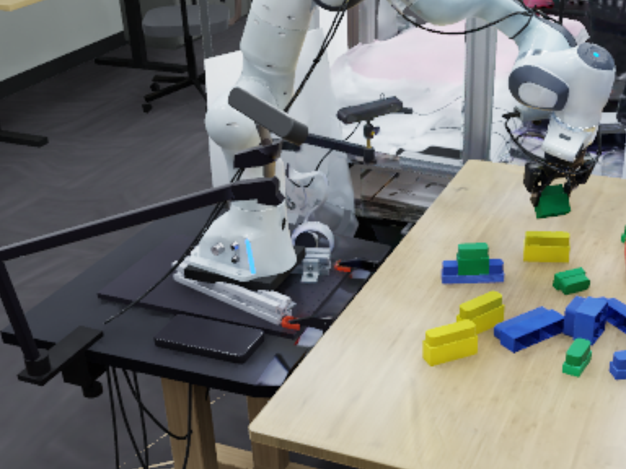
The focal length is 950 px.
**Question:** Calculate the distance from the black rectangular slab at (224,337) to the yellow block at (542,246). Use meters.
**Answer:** ~0.68 meters

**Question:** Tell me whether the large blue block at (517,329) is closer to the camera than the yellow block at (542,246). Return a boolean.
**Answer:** True

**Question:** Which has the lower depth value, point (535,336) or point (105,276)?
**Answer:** Point (535,336)

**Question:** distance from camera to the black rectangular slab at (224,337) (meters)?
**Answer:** ~1.83 meters

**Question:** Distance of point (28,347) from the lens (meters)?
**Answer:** ~1.73 meters

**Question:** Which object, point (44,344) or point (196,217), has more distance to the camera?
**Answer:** Point (196,217)

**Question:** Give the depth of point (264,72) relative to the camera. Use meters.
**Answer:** ~1.81 meters

